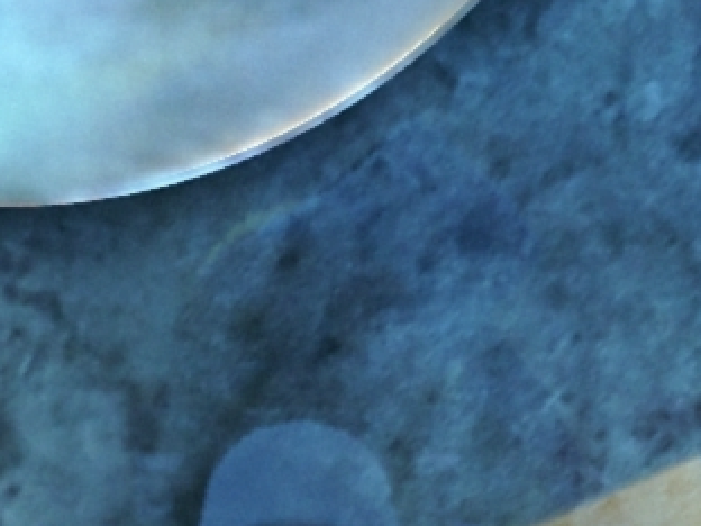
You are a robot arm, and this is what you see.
pixel (97, 100) depth (from camera): 225 millimeters
pixel (174, 100) depth (from camera): 226 millimeters
pixel (135, 68) depth (from camera): 225 millimeters
pixel (19, 187) depth (from camera): 227 millimeters
pixel (14, 84) depth (from camera): 224 millimeters
pixel (102, 180) depth (from camera): 228 millimeters
Distance (pixel (14, 84), pixel (97, 100)): 12 millimeters
camera-to-pixel (362, 50) distance: 226 millimeters
